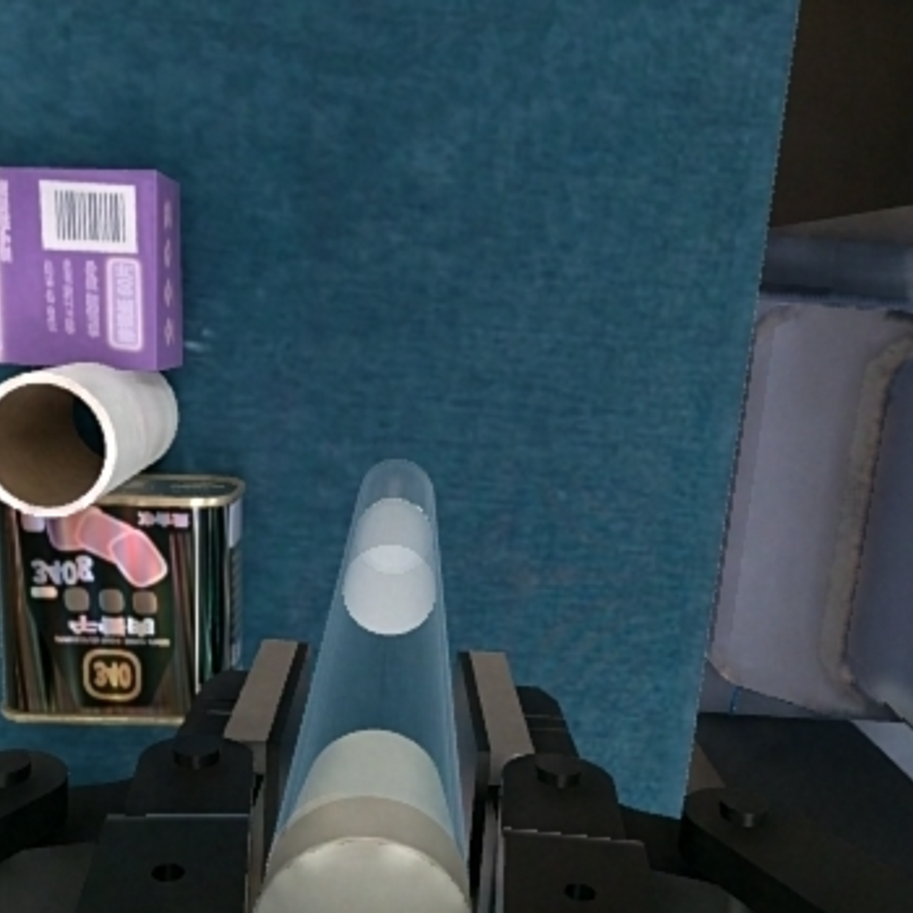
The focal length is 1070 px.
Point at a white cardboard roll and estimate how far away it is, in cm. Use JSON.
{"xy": [139, 408], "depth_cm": 38.2}
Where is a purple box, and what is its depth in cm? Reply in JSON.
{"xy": [84, 243], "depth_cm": 38.2}
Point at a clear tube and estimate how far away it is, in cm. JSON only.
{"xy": [397, 744], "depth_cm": 11.7}
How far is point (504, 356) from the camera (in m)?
0.438
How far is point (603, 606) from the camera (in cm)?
46.2
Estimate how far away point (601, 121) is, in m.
0.420
